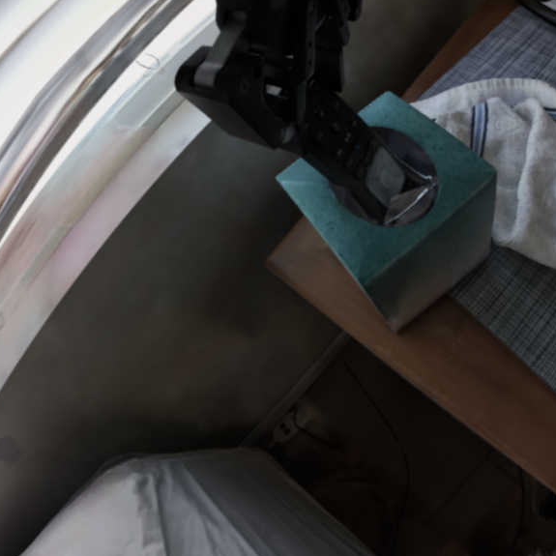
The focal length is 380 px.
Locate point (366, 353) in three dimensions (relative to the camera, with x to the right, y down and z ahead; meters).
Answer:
(0.223, 0.190, 0.933)

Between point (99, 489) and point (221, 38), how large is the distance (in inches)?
17.82

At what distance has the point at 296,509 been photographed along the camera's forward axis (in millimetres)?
475

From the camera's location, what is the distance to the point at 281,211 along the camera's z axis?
0.518 meters

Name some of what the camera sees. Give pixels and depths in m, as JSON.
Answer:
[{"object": "teal box", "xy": [376, 256], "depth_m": 0.217}]

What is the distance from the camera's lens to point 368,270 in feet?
0.709

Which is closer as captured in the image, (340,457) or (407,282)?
(407,282)

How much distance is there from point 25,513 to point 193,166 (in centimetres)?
66.9

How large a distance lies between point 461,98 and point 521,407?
0.326 m

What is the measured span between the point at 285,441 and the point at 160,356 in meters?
0.548

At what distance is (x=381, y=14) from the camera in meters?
0.422

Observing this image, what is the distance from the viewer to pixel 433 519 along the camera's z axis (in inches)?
28.04

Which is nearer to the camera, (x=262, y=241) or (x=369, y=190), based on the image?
(x=369, y=190)

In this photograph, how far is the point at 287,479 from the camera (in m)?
0.559

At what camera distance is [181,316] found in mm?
499

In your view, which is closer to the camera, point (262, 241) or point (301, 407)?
point (262, 241)

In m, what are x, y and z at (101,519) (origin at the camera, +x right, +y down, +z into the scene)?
(-0.197, 0.279, 0.344)

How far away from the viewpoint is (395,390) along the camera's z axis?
87.1 centimetres
